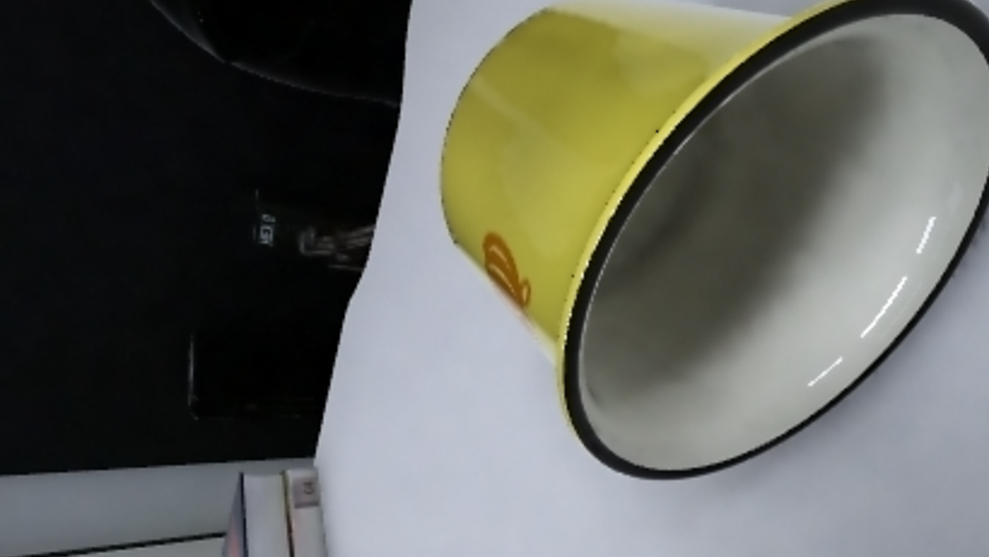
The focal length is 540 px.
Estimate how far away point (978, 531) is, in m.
0.116
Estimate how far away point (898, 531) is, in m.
0.128
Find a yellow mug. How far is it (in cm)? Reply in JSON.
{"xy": [773, 225], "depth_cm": 15.0}
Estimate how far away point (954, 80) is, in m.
0.092
